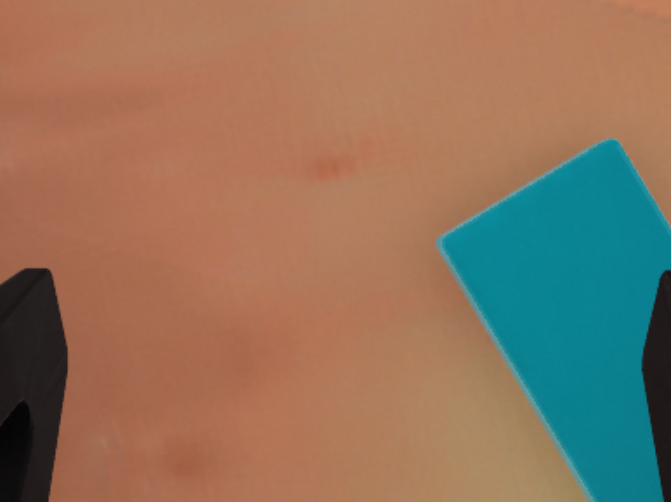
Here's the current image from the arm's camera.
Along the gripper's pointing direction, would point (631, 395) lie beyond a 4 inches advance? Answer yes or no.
No.
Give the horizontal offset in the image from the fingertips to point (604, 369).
Right by 5.4 centimetres.
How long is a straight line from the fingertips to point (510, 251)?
10.4 centimetres.
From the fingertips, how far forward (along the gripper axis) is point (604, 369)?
6.8 centimetres.
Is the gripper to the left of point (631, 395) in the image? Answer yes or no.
Yes.
